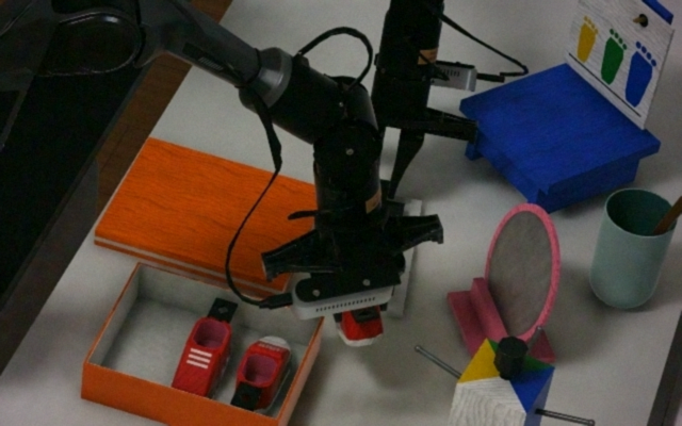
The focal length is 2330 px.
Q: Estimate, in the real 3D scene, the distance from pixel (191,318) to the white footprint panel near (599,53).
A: Around 1.7 ft
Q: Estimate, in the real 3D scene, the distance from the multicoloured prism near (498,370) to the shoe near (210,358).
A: Around 1.1 ft
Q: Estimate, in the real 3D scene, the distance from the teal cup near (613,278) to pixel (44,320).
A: Around 1.8 ft
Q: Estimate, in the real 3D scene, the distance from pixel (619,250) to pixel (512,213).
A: Around 0.4 ft
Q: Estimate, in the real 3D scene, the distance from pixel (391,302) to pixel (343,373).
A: Around 0.3 ft
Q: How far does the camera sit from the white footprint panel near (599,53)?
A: Around 7.9 ft
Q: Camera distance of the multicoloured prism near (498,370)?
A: Around 6.3 ft
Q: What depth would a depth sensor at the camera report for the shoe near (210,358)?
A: Around 7.0 ft
